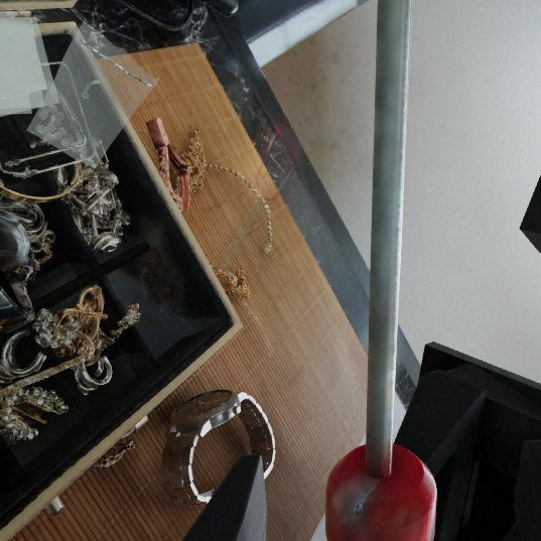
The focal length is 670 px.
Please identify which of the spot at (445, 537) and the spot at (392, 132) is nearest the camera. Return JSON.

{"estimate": "spot at (392, 132)"}

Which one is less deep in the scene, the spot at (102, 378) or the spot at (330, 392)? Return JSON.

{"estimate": "spot at (102, 378)"}

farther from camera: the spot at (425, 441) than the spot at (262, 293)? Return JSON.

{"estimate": false}

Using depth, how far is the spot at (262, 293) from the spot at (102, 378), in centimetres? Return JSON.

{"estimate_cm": 15.1}

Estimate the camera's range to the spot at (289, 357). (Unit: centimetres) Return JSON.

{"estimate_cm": 45.7}

